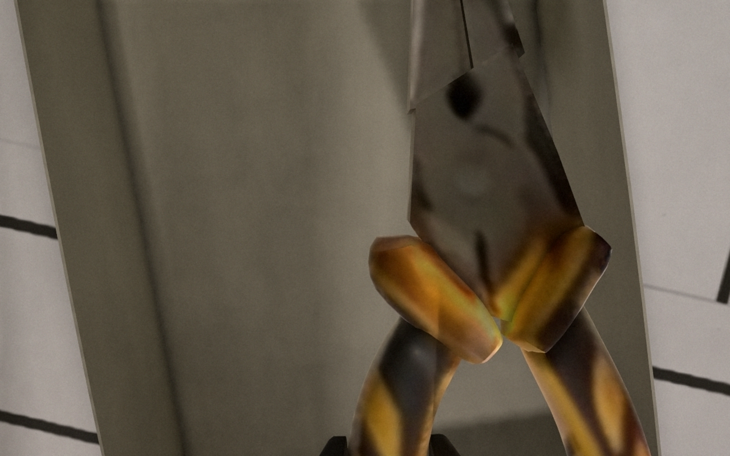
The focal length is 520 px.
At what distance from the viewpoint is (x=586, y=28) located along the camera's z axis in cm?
13.5

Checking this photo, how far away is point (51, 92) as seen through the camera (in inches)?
5.34

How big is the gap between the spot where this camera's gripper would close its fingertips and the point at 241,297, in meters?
0.085

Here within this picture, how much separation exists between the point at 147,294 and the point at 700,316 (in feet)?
0.596

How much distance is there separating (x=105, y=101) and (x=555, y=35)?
13.8cm

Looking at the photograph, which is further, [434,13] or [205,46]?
[205,46]

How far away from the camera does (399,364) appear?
9.0 centimetres

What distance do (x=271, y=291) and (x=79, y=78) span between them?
0.085 meters

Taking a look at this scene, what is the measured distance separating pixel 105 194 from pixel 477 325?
119mm

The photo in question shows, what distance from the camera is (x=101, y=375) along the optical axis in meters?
0.140

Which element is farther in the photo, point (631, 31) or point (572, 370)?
point (631, 31)

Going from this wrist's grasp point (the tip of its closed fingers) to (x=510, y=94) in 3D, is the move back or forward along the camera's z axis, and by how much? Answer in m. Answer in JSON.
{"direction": "back", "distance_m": 0.017}

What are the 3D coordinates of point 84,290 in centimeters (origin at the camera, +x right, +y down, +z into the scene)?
(-7.5, 1.7, 13.8)

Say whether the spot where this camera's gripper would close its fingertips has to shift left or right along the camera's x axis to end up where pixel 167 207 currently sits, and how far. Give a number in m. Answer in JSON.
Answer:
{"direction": "left", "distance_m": 0.069}

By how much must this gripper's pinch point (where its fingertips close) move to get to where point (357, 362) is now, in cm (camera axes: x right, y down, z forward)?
(-0.7, -0.2, 6.9)

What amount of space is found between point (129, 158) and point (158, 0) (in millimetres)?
51

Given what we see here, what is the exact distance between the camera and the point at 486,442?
0.575 ft

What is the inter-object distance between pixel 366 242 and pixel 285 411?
0.063 m

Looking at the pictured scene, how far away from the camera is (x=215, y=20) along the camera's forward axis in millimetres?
165

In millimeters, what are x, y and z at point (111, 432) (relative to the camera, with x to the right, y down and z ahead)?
(-68, 55, 141)

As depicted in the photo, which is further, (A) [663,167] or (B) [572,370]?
(A) [663,167]

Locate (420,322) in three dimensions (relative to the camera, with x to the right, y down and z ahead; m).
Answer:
(0.009, 0.016, 0.088)

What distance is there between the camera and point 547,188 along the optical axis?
0.089m

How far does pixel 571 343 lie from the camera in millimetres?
88

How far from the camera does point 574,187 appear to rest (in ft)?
0.516
